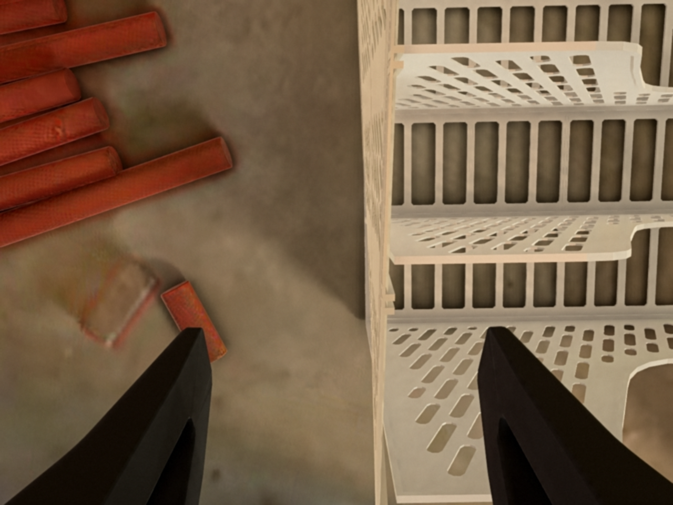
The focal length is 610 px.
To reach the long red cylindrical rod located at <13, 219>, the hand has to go left.
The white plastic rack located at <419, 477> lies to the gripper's right.
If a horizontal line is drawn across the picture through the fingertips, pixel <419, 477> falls below it.
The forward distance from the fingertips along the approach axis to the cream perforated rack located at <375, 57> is 7.9 inches.
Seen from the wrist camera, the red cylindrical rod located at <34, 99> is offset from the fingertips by 8.7 inches to the left.
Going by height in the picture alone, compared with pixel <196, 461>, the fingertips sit higher.
